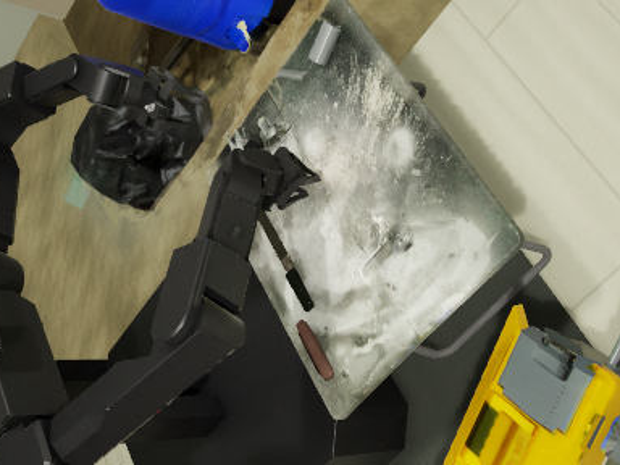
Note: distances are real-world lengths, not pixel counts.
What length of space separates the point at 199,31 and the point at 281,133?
14.05 inches

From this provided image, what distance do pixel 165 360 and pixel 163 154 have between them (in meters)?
0.92

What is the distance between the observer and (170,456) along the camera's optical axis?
79.50 inches

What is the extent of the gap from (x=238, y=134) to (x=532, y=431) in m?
0.80

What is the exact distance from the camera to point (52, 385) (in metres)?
1.51

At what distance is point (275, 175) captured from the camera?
1.53m

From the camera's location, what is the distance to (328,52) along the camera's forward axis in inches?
65.96

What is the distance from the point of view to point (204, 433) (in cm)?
191.8

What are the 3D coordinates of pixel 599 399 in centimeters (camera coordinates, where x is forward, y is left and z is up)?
(135.1, -42.5, -24.5)

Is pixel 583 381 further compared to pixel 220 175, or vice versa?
pixel 220 175

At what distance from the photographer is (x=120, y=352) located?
219.2 cm

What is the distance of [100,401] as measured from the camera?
1352 millimetres

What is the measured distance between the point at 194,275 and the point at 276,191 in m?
0.30

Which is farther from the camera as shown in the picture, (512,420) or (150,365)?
(512,420)

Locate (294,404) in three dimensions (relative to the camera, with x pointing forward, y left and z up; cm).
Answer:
(176.4, 3.0, -33.1)

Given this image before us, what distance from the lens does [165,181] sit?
2.15 m

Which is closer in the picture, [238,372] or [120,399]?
[120,399]

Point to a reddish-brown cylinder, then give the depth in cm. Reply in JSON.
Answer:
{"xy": [326, 372], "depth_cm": 160.1}
